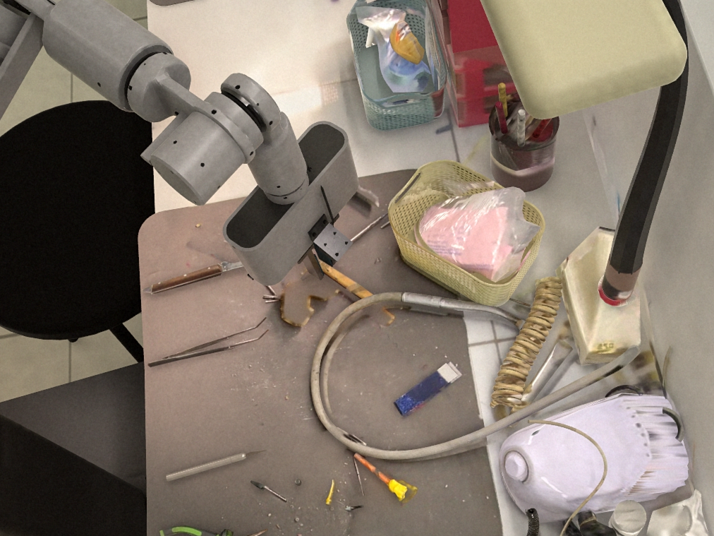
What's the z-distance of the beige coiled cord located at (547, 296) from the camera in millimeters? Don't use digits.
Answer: One thousand three millimetres.
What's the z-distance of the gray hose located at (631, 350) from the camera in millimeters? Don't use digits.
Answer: Nine hundred forty-six millimetres.
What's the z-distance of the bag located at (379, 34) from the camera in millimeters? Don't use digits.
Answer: One thousand one hundred seventy-eight millimetres.
